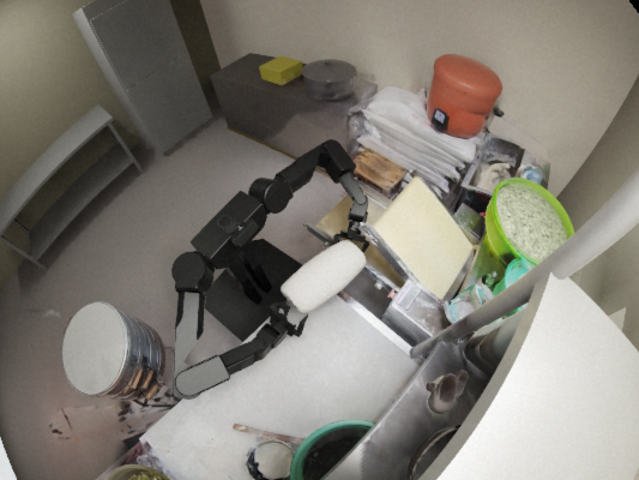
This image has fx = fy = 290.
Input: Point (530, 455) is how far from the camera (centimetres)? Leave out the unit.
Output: 19.4
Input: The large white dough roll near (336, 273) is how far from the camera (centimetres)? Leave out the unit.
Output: 103.0
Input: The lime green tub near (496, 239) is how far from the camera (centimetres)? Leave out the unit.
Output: 92.6
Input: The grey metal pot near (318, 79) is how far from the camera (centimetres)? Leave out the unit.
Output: 181.4
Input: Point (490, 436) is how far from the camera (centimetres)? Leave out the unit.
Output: 21.5
